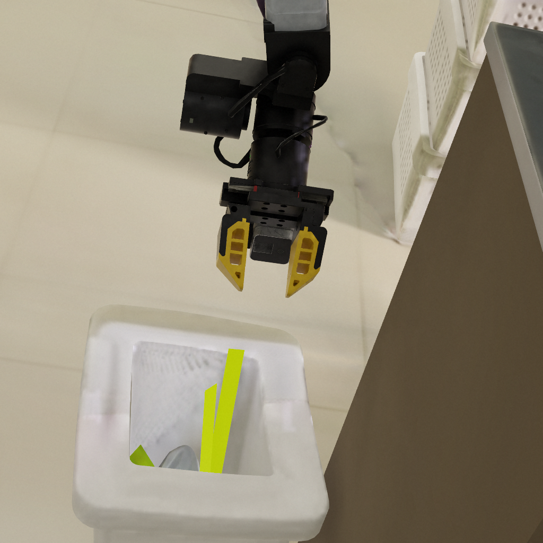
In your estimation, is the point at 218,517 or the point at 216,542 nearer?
the point at 218,517

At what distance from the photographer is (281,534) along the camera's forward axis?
0.988 m

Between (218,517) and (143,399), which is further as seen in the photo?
(143,399)

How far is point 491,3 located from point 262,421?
0.849 m

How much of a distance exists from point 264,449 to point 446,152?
2.890 ft

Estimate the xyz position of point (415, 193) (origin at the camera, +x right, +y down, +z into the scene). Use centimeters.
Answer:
(26.3, -14.2, 183.2)

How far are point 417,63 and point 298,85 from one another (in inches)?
45.34

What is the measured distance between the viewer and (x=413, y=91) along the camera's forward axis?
1956mm

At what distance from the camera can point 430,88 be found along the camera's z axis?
1.908m

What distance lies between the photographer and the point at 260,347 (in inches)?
45.41

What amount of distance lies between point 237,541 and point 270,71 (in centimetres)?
47.6

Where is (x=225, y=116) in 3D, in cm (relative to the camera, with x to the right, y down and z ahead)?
(-4.3, -14.5, 94.5)

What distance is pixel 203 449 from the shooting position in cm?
111.7

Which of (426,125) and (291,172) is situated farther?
(426,125)

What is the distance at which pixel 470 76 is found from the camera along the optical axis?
5.451 ft

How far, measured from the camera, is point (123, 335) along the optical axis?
3.679ft

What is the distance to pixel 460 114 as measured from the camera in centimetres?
172.3
